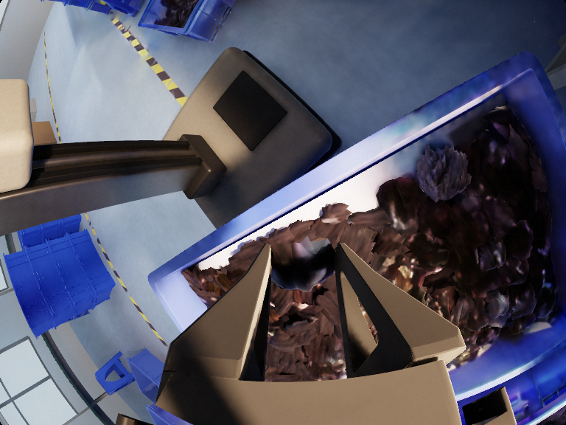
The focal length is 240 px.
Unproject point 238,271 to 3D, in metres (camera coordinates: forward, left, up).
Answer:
(0.377, 0.072, -0.095)

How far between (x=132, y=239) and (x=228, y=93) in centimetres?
117.9

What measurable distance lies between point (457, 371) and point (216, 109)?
2.788 feet

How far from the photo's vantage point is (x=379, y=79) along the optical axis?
25.93 inches

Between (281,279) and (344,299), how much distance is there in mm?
34

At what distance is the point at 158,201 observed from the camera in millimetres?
1148

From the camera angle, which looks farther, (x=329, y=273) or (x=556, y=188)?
(x=556, y=188)

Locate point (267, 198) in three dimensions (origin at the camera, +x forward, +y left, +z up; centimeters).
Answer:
(26.0, 1.7, 1.5)

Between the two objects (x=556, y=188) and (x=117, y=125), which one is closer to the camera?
(x=556, y=188)

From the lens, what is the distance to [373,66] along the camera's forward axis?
25.75 inches

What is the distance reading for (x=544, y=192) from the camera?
0.185m

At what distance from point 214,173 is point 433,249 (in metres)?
0.566

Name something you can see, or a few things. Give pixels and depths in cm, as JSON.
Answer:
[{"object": "blue bin", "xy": [206, 30], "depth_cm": 77.4}]

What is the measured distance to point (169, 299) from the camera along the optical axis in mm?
389

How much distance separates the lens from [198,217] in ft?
3.463

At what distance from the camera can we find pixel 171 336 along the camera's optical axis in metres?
1.415

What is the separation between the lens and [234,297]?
7.2cm

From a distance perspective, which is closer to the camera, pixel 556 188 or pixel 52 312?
pixel 556 188
